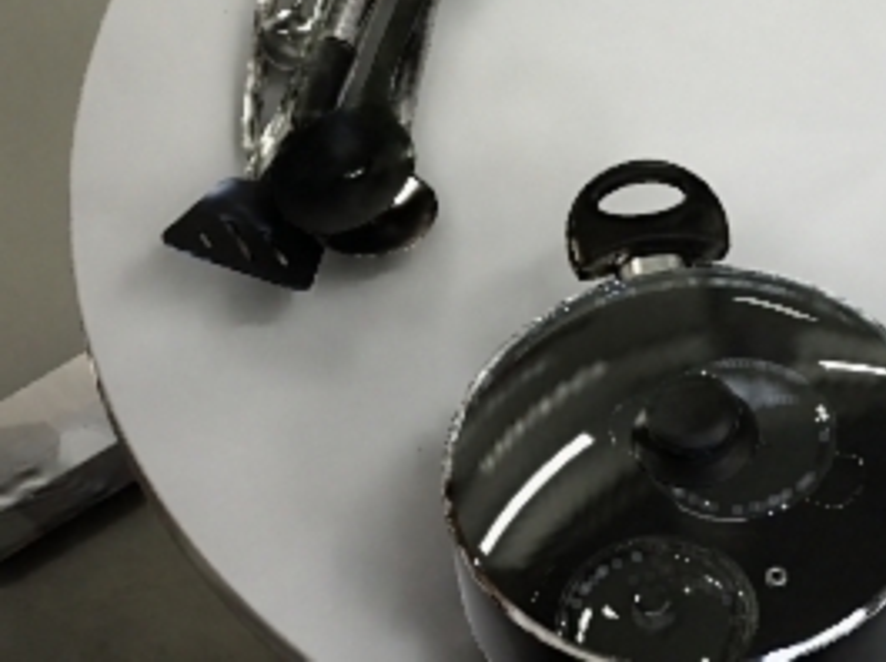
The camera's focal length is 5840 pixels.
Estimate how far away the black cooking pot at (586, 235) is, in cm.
295.7
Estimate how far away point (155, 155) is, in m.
3.136
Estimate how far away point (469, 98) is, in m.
3.164
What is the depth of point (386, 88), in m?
3.131
